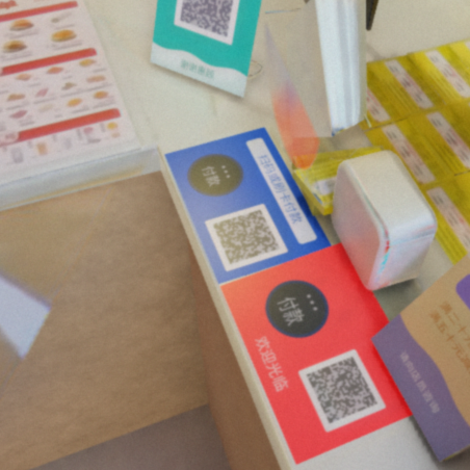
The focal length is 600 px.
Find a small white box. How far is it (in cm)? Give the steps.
Position in the image: (385, 199)
Edge pixels: (353, 158), (413, 278)
Span in the image = √((413 - 353)² + (278 - 158)²) = 134 px
True span ≈ 11.3 cm
Depth = focal length × true span / span in the image = 600 × 11.3 / 134 = 50.6 cm
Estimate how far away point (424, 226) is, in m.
0.454
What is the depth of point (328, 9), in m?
0.475
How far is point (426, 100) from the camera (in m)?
0.654
